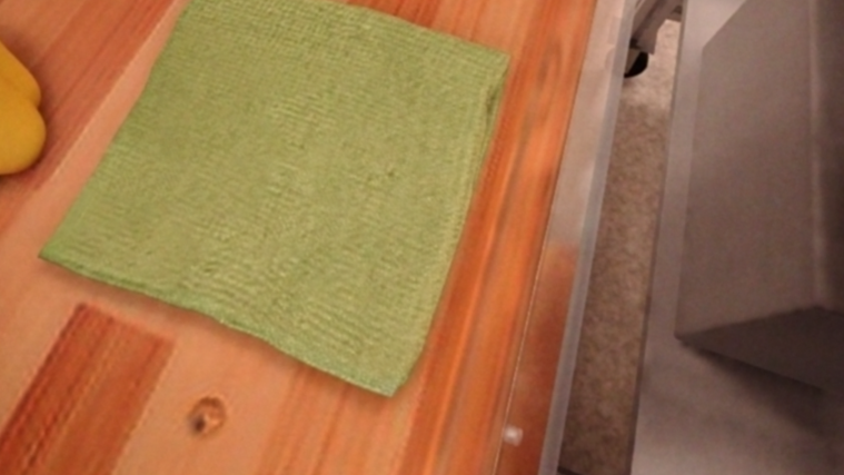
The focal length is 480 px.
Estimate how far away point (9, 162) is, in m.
0.134
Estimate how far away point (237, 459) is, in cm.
10.9
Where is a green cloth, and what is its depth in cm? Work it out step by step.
Position in the image: (296, 128)
Edge pixels: (136, 101), (462, 231)
Size in the image = √((462 - 136)² + (231 - 101)²) = 351 px
True size ≈ 10.3 cm
Depth = focal length × true size / size in the image = 480 × 10.3 / 351 = 14.1 cm
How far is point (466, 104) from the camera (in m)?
0.138
